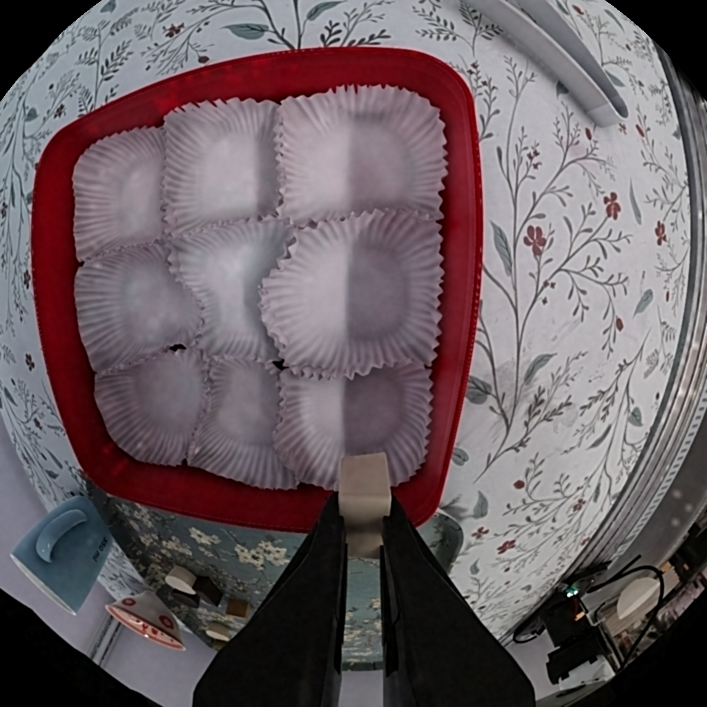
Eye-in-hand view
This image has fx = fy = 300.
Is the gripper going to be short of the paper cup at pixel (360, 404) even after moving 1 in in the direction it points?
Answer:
Yes
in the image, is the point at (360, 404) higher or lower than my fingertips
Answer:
Higher
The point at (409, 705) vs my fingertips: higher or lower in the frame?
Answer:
Lower
